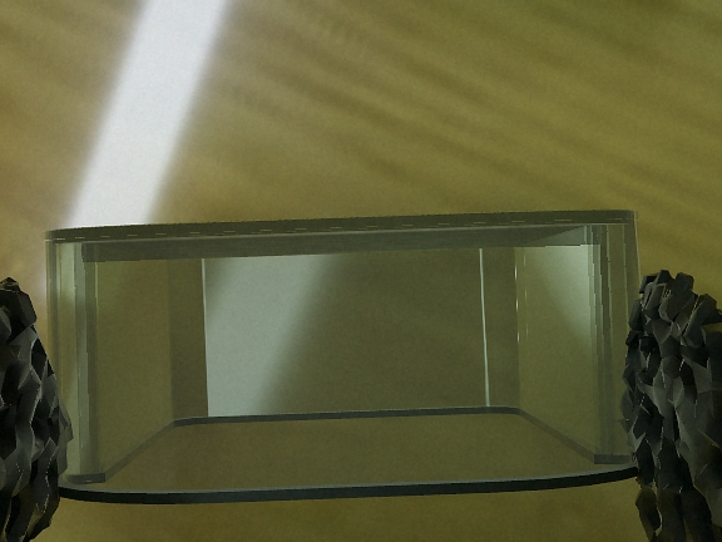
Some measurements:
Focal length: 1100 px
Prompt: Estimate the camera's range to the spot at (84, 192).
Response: About 17.0 centimetres.

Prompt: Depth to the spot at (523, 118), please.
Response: That's 17.3 centimetres.

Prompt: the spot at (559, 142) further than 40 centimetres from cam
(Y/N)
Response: N

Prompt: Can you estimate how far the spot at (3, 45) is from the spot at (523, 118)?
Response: About 8.1 centimetres, straight-line.

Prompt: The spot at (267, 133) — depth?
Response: Looks like 17.1 centimetres.

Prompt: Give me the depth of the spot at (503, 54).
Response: 17.1 centimetres from the camera.

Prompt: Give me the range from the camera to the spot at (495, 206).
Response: 17.4 centimetres.

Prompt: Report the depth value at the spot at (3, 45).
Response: Roughly 16.7 centimetres from the viewpoint.

